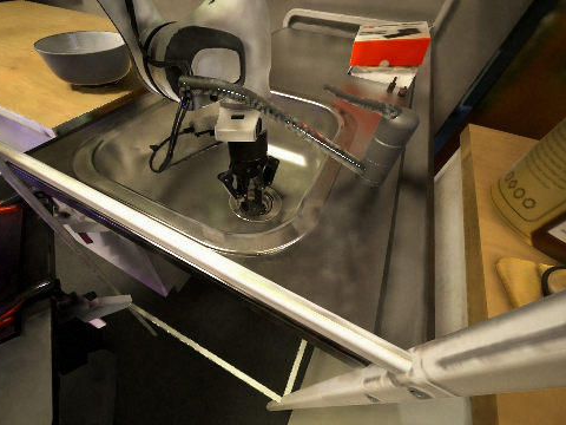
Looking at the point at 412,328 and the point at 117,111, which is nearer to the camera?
the point at 412,328

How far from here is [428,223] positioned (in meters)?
0.239

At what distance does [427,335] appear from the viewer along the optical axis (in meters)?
0.168

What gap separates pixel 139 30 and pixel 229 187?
26.8 centimetres

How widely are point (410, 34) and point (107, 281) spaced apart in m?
0.976

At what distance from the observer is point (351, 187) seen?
1.188ft

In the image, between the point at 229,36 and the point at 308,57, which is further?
the point at 308,57

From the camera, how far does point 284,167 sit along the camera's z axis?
61.4cm

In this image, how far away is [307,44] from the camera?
33.84 inches

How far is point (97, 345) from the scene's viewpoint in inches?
31.12

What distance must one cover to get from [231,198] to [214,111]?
10.20 inches

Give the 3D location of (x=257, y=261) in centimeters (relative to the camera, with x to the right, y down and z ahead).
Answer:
(-3.1, 5.3, 25.3)

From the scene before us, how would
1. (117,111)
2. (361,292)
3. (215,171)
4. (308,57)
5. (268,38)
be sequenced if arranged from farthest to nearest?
1. (308,57)
2. (215,171)
3. (117,111)
4. (268,38)
5. (361,292)

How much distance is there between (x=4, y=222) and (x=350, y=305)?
0.620m

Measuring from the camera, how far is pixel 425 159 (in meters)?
0.323

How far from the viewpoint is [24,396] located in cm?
24.4

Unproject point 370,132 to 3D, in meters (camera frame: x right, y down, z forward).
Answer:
(0.158, -0.152, 0.479)
